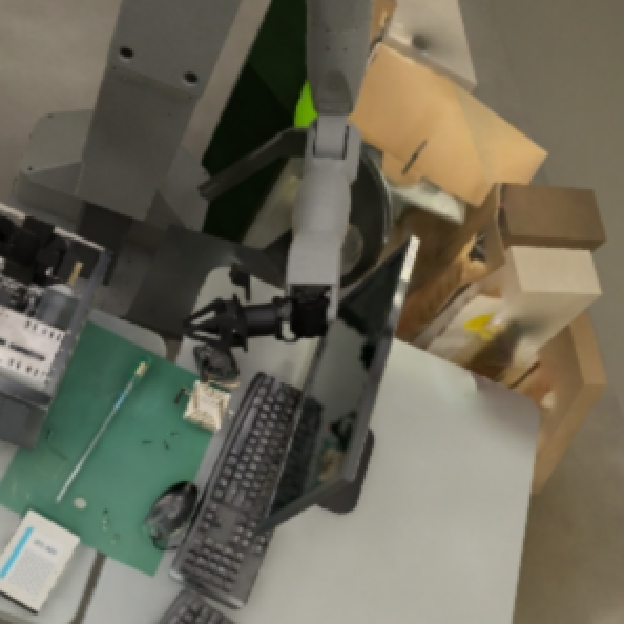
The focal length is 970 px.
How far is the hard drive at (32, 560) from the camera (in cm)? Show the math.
Physical size ≈ 14.9 cm
Edges: (10, 600), (54, 523)
Size in pixels = sqrt((54 - 10)^2 + (600 - 523)^2) = 89 px
Distance = focal length * physical size / size in pixels = 970 * 14.9 / 89 = 162.4 cm
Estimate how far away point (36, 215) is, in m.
2.499
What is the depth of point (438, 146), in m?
2.173
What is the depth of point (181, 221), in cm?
244.3
